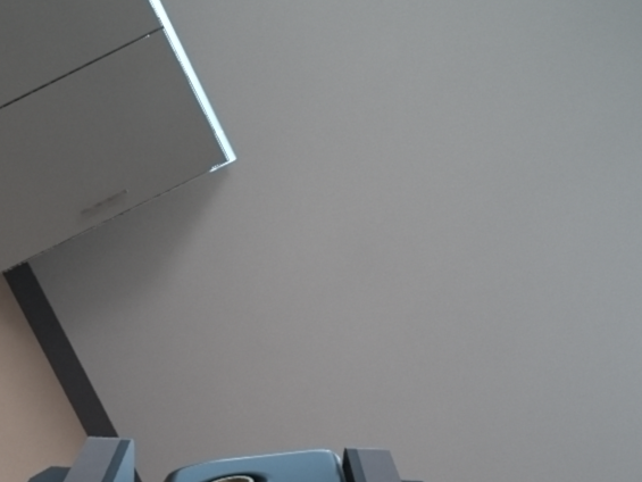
What's the camera's distance to the spot at pixel (43, 478)?
(A) 8 cm
(B) 14 cm
Answer:
B
how far the spot at pixel (310, 456) from the spot at pixel (336, 471)
(A) 1 cm
(B) 2 cm
Answer:
A
Estimate how far from the lens the spot at pixel (103, 467) is.
(A) 8 cm
(B) 14 cm
Answer:
B
camera to the spot at pixel (336, 471) distance pls
(A) 7 cm
(B) 15 cm
Answer:
B
